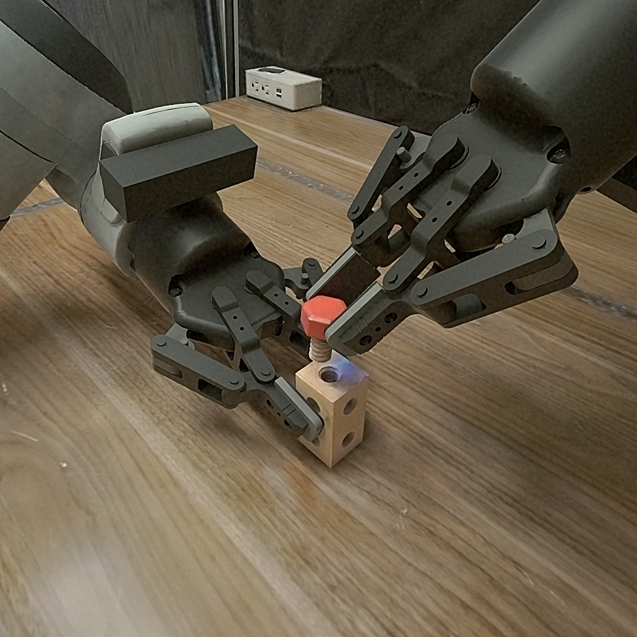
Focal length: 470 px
the wooden block at x=346, y=407 distance to camera (inches): 11
more distant of the white power outlet box at x=302, y=97 / point x=351, y=512: white power outlet box at x=302, y=97
the red screw at x=316, y=316 / point x=326, y=545 distance (inches): 5
